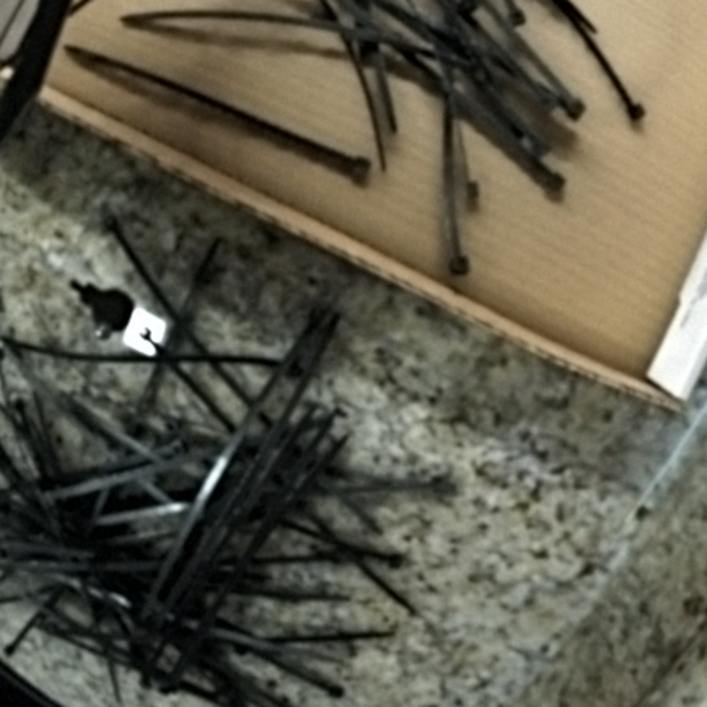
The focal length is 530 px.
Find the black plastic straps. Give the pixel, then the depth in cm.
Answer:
[109, 575], 26.1 cm

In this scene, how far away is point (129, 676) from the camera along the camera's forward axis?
297mm

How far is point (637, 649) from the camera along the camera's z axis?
0.19m

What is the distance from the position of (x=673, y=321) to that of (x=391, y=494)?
15.6 centimetres

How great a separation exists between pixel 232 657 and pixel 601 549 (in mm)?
219

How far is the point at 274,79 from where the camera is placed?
225 millimetres

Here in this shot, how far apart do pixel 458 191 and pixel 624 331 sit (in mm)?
100

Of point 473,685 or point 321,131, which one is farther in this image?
point 473,685

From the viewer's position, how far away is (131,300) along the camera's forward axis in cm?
12.2

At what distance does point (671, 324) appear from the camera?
8.28 inches

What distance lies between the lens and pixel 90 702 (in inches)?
12.22

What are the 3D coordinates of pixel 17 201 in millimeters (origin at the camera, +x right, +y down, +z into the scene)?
(-198, -81, 257)

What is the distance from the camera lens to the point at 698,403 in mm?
221

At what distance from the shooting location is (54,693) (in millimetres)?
316

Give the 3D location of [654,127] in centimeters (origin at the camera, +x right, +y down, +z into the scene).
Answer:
(13.9, -10.5, 20.3)

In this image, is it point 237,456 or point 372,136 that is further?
point 237,456

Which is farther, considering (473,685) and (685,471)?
(473,685)

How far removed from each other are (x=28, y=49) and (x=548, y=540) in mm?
271
